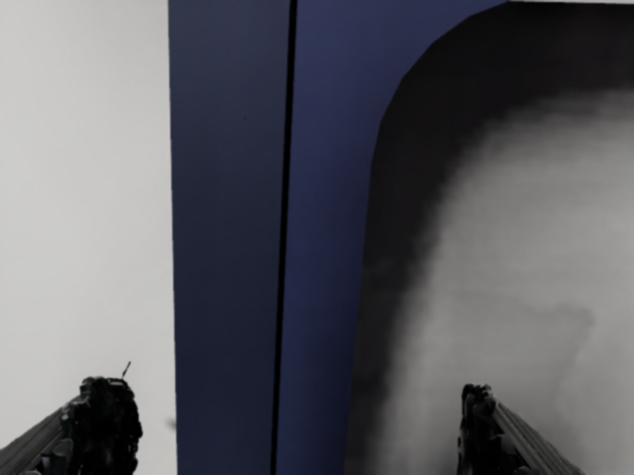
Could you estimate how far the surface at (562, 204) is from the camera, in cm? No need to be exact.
Its depth is about 12 centimetres.

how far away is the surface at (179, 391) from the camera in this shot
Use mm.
Estimated at 66 millimetres.

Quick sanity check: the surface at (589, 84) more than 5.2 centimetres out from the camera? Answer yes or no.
yes

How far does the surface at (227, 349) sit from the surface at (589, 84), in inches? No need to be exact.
Close to 3 inches.

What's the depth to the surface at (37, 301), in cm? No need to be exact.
I'd estimate 16 centimetres.

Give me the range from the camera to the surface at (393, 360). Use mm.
Somewhere near 141 millimetres.

